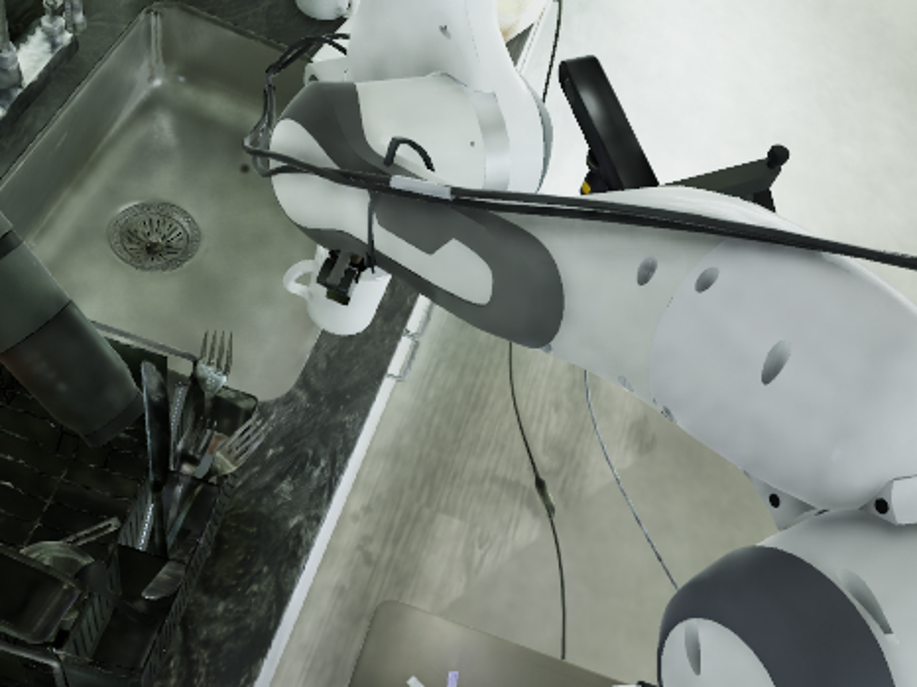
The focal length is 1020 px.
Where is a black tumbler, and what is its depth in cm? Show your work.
Location: (69, 341)
Opposite edges: (12, 372), (82, 311)
Size in the image = √((82 − 12)² + (372 − 311)²) = 93 px
Physical size ≈ 7.3 cm
Depth = focal length × physical size / size in the image = 1020 × 7.3 / 93 = 80.1 cm
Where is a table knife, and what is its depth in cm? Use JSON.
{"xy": [162, 432], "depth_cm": 83.2}
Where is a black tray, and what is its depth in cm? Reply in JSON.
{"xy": [26, 603], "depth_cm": 70.8}
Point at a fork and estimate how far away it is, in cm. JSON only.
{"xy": [231, 459], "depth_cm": 85.9}
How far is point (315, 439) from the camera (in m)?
1.08
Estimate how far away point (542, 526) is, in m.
2.08
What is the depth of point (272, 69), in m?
0.81
